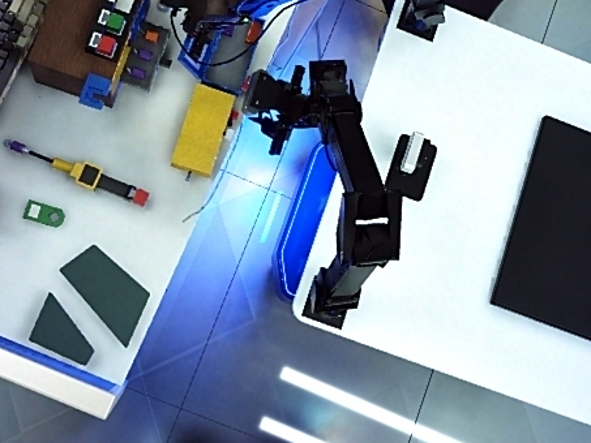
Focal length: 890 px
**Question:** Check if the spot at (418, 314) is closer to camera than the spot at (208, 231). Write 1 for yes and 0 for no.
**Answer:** 1

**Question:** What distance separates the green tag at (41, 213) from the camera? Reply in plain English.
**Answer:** That's 1.58 metres.

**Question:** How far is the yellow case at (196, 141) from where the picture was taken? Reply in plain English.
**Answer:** About 1.62 metres from the camera.

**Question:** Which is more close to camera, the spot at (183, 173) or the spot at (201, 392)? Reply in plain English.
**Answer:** The spot at (183, 173) is the nearer one.

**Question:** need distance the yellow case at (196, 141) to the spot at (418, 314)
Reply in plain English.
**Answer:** Around 0.53 metres.

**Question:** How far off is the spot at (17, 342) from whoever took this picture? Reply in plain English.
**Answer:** 1.55 metres or so.

